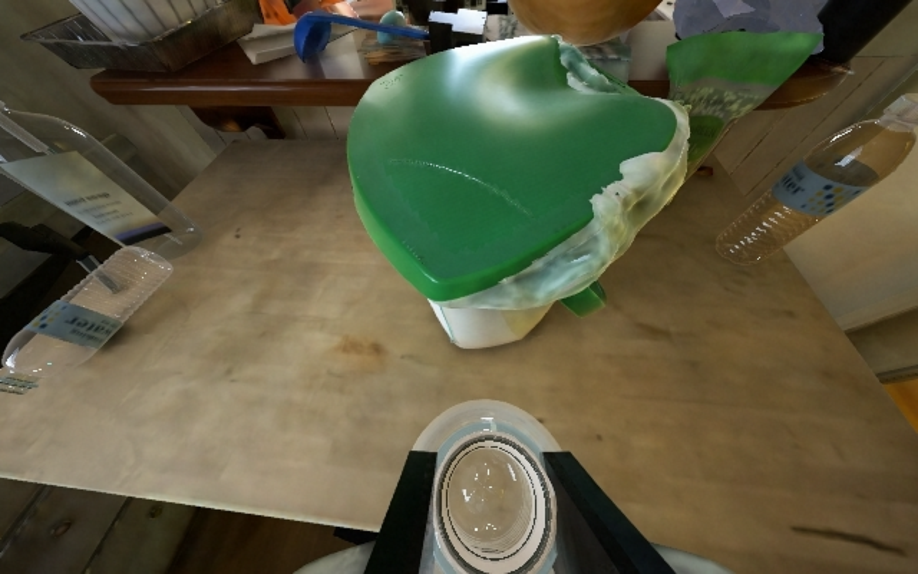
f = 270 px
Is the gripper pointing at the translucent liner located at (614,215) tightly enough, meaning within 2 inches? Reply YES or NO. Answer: NO
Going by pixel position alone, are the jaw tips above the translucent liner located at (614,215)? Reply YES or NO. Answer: NO.
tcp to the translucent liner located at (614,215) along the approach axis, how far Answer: 6.0 centimeters or so.
